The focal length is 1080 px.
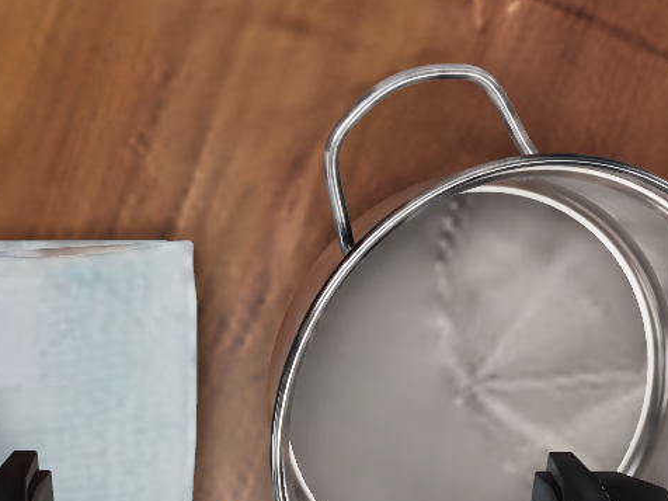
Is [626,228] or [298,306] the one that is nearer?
[298,306]

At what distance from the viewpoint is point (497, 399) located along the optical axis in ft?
0.754

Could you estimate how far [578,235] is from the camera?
229 millimetres

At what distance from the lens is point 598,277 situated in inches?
9.13

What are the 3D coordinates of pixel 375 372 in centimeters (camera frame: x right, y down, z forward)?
(0.8, 2.5, 22.1)

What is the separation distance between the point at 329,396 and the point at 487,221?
4.8 cm

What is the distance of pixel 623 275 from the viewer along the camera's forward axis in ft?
0.766

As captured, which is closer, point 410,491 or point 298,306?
point 298,306

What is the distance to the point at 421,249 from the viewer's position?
219mm

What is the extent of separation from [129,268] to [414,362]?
0.063 m

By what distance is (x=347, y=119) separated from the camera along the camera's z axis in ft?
0.599

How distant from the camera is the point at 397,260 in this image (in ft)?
0.715

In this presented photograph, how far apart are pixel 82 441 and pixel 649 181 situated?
0.113m

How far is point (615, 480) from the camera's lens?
0.114m

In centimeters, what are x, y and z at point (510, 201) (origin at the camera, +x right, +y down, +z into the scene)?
(3.6, -1.0, 22.3)

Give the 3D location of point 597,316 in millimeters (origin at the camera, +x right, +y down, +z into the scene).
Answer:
(55, 14, 233)

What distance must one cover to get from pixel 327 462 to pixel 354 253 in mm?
57

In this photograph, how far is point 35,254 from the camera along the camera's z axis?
19.3 cm

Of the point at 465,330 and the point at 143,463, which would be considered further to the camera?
the point at 465,330

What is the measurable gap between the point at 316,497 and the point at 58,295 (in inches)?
2.68

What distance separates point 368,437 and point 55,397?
0.064 metres
